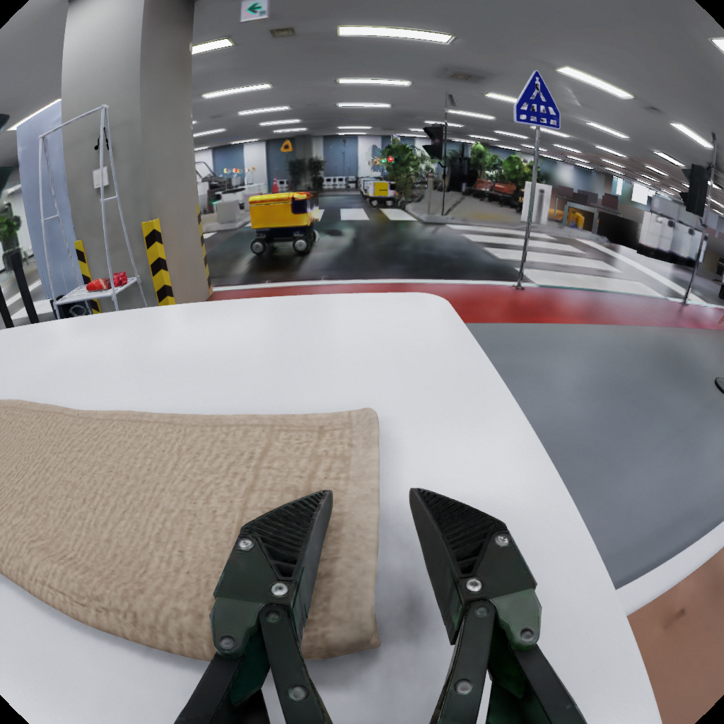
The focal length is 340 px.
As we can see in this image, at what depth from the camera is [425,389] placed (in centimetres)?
27.4

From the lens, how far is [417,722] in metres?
0.08

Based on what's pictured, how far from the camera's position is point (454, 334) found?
356 mm

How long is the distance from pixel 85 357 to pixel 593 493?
4.826 feet

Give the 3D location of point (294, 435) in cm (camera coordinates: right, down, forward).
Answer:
(-4.4, 4.9, 21.6)

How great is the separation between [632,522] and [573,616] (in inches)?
48.57

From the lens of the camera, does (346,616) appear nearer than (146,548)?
Yes

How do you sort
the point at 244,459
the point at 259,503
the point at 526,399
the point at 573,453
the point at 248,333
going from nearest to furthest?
1. the point at 259,503
2. the point at 244,459
3. the point at 248,333
4. the point at 573,453
5. the point at 526,399

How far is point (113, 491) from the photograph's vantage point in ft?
0.54

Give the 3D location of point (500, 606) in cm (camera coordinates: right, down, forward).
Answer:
(3.9, 7.0, 7.3)

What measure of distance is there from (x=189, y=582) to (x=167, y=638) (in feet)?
0.10

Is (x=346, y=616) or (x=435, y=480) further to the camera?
(x=435, y=480)

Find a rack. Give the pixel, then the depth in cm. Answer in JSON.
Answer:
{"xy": [113, 290], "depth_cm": 151.1}

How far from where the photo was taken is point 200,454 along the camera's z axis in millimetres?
200

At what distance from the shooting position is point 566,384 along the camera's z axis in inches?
62.53

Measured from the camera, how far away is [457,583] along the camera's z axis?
86mm

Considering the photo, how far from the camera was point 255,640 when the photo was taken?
0.222 feet

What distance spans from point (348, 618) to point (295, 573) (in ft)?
0.13
